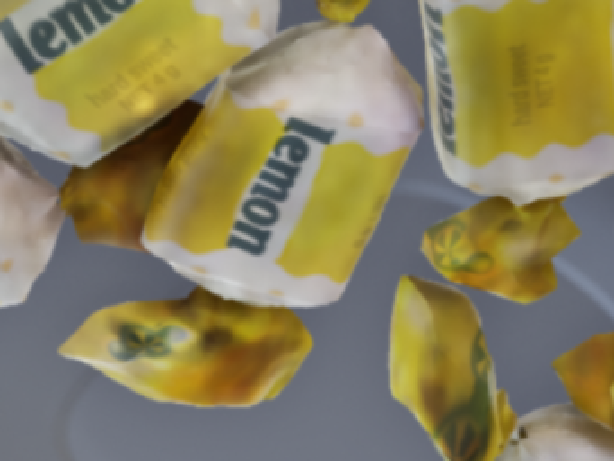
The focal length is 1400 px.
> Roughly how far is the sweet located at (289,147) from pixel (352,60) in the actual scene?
around 8 millimetres
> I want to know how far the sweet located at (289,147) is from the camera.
around 105 millimetres
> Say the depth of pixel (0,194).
around 106 millimetres
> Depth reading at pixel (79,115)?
around 99 millimetres
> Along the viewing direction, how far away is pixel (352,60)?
around 103 millimetres
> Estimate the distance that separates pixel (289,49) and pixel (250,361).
around 32 millimetres
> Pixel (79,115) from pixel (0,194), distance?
around 11 millimetres
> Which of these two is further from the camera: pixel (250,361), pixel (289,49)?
pixel (250,361)
